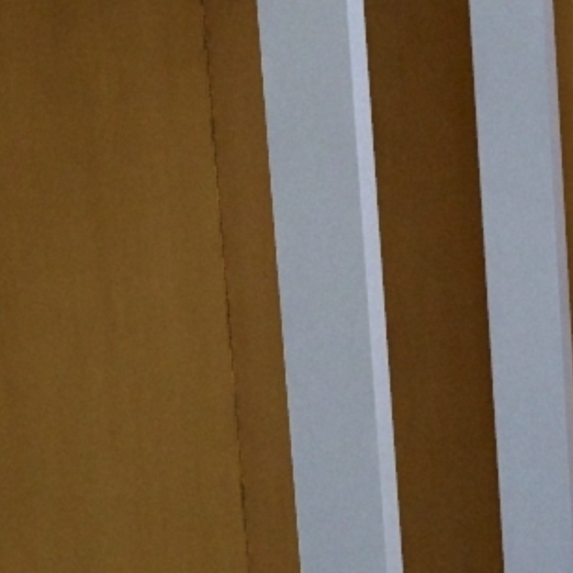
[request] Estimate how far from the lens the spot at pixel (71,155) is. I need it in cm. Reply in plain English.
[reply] The depth is 279cm.
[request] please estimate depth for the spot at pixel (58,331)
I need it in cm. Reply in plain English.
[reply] Roughly 283cm.
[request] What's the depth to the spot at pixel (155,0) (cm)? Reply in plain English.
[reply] That's 275cm.
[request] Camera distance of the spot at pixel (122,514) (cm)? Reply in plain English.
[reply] Approximately 286cm.
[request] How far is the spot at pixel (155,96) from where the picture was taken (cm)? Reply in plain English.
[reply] 277cm, roughly.
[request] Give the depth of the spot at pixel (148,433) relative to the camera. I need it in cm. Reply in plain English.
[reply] Roughly 284cm.
